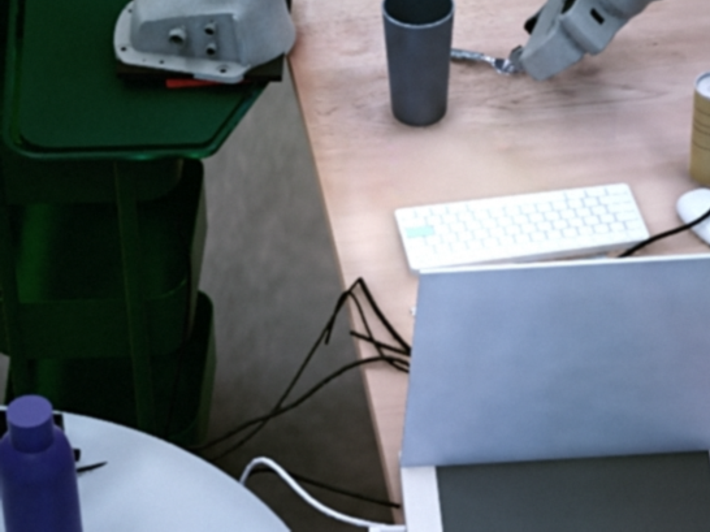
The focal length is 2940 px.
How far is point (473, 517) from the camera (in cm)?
301.6
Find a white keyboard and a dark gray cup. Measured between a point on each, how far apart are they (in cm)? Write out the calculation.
White keyboard: at (429, 233), depth: about 337.3 cm
Dark gray cup: at (410, 27), depth: about 342.6 cm
Difference in the image plane: about 24.0 cm
Depth difference = 342.6 - 337.3 = 5.3 cm
Straight-line distance = sqrt(difference in the image plane^2 + depth difference^2) = sqrt(24.0^2 + 5.3^2) = 24.6 cm
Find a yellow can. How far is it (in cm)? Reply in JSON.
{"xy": [706, 163], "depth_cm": 342.3}
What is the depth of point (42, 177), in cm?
361.1
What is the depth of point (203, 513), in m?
3.041
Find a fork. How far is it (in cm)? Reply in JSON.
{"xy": [505, 68], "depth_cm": 362.2}
